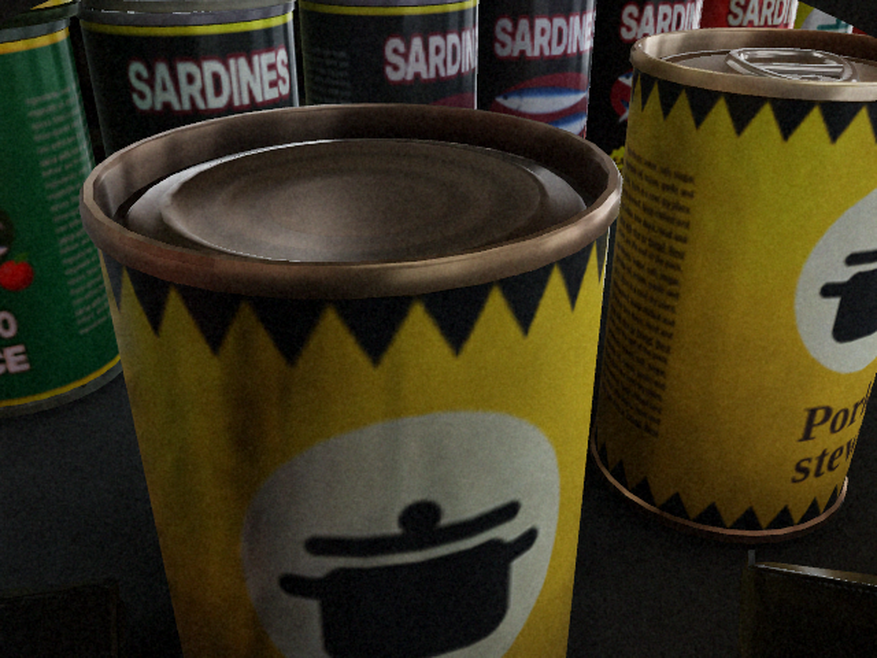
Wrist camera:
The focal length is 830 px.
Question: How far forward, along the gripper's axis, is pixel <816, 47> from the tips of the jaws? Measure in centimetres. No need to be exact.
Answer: 7 cm

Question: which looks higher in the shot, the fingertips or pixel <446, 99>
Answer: pixel <446, 99>

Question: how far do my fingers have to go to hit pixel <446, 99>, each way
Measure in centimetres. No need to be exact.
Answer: 0 cm right, 8 cm up and 14 cm forward

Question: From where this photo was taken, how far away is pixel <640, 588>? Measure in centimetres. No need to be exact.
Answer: 15 cm

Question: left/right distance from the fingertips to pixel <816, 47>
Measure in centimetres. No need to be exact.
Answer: 7 cm right

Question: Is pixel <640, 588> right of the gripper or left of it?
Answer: right

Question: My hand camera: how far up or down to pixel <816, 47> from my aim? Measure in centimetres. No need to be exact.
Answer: 8 cm up

